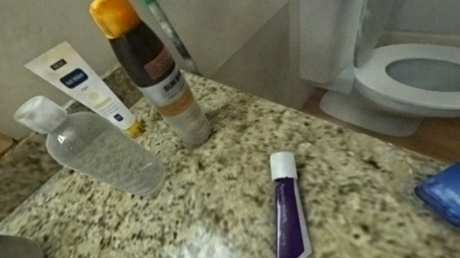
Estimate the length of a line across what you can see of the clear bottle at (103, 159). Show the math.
Real size ≈ 6.2 cm
Opposite edges: (96, 179), (117, 126)
Size in pixels = √((117 − 96)² + (179 − 126)²) = 57 px
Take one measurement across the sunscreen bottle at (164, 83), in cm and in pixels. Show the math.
Real size ≈ 5.0 cm
Opposite edges: (145, 96), (181, 72)
Size in pixels = √((181 − 145)² + (96 − 72)²) = 43 px
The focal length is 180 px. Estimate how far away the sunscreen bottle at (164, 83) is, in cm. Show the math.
Distance = focal length × real size / size in pixels = 180 × 5.0 / 43 = 20.9 cm
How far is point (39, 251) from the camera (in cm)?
24.6
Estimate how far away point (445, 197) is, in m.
0.152
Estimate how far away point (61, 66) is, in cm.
23.2
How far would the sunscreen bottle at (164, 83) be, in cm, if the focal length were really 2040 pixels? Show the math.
Distance = focal length × real size / size in pixels = 2040 × 5.0 / 43 = 237.2 cm
